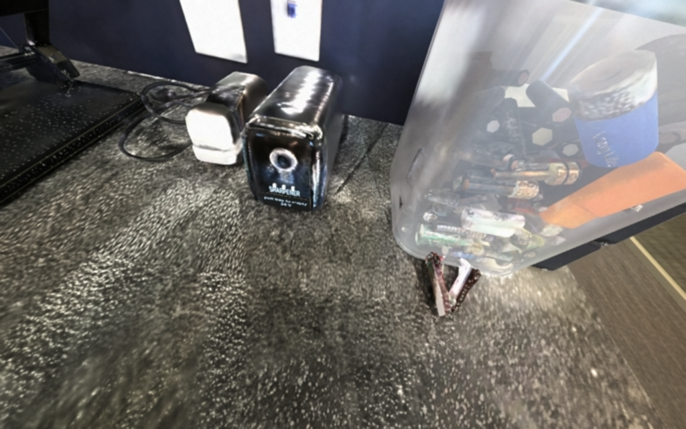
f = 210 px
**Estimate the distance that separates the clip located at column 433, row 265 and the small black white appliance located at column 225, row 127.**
10.3 in.

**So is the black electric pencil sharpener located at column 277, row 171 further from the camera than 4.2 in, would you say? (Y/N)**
Y.

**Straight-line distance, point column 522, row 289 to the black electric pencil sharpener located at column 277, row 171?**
11.2 in.

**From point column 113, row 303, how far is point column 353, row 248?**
7.9 in.

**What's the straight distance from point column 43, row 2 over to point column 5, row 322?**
13.4 in.

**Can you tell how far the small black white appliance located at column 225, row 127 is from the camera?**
9.2 in.

